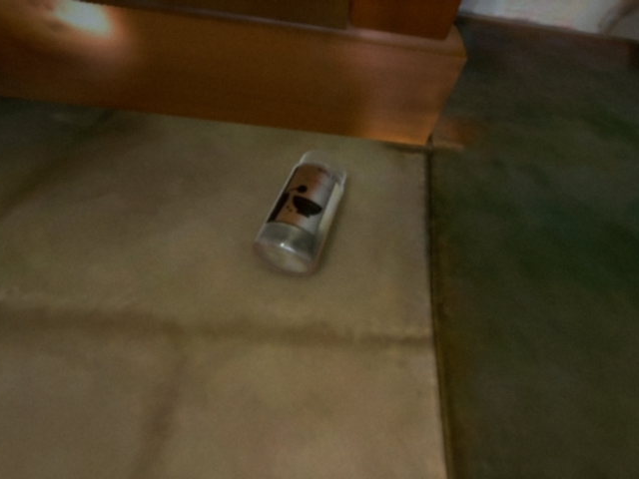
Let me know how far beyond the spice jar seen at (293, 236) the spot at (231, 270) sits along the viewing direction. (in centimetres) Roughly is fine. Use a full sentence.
Along the optical axis, the spot at (231, 270) is offset behind the spice jar seen at (293, 236) by 3 centimeters.
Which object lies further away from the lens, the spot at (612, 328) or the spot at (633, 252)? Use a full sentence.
As for the spot at (612, 328) and the spot at (633, 252), the farther away is the spot at (633, 252).
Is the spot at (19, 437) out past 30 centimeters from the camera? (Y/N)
N
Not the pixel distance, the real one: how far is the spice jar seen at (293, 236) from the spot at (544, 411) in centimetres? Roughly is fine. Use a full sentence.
The distance separating the spice jar seen at (293, 236) and the spot at (544, 411) is roughly 18 centimeters.
